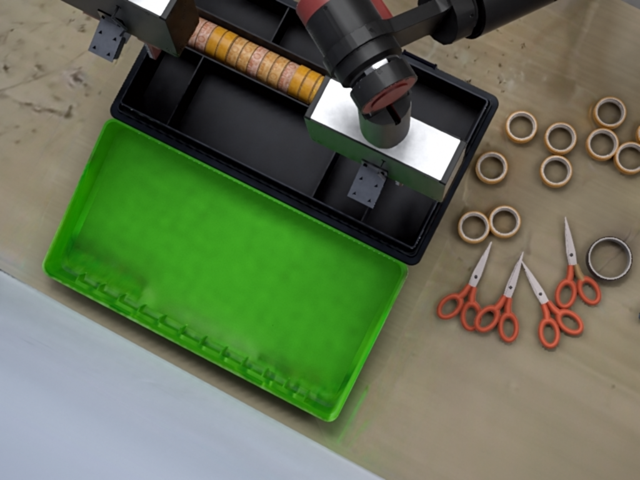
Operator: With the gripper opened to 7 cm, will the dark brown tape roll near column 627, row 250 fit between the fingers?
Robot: Yes
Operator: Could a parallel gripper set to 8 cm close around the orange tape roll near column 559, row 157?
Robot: Yes
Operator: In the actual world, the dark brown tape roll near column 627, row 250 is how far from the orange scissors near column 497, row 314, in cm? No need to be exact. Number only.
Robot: 16
